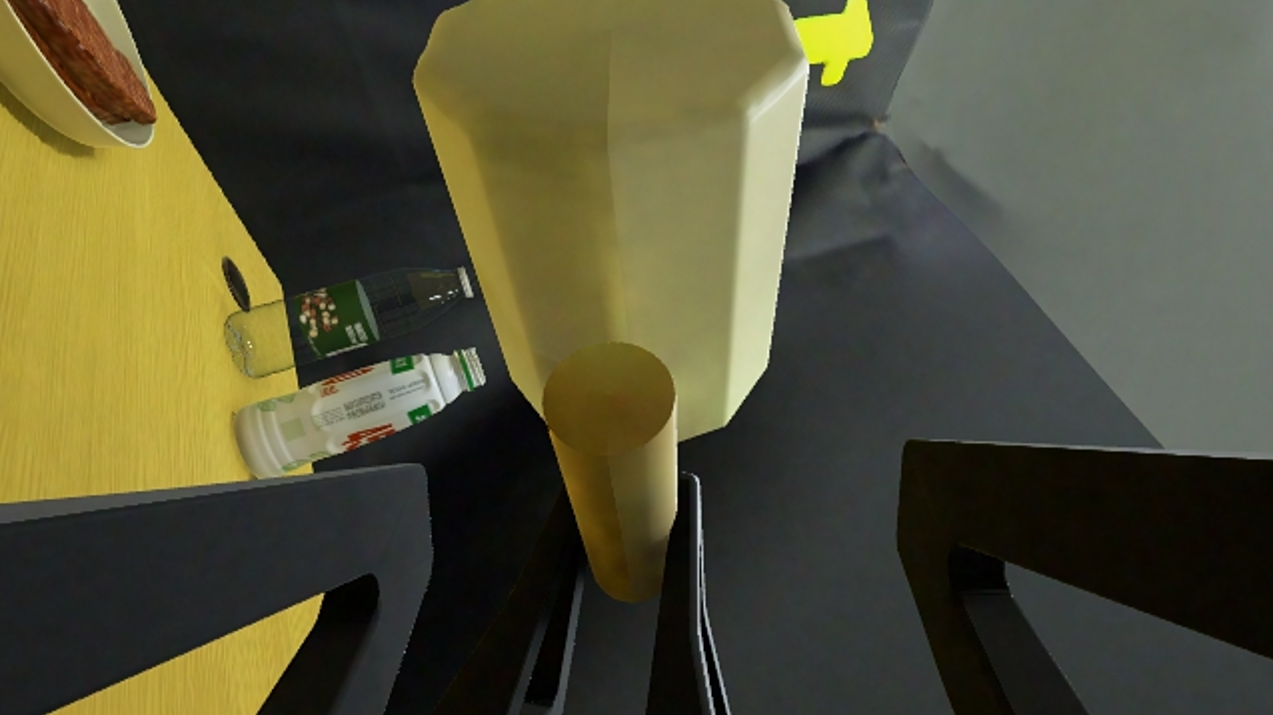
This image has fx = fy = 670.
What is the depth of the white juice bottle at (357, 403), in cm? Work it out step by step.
True size ~ 6.2 cm
Opposite edges: (348, 373), (370, 441)
Apparent size = sqrt((370 - 348)**2 + (441 - 373)**2) = 71 px
Distance = focal length * true size / apparent size = 670 * 6.2 / 71 = 58.5 cm
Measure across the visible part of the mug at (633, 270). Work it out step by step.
True size ~ 8.0 cm
Opposite edges: (491, 318), (787, 219)
Apparent size = sqrt((787 - 491)**2 + (318 - 219)**2) = 312 px
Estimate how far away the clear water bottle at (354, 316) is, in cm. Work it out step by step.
True size ~ 6.2 cm
Opposite edges: (344, 281), (362, 345)
Apparent size = sqrt((362 - 344)**2 + (345 - 281)**2) = 66 px
Distance = focal length * true size / apparent size = 670 * 6.2 / 66 = 62.9 cm
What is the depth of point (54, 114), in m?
0.389
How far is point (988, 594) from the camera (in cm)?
6.6
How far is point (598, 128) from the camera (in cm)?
11.6
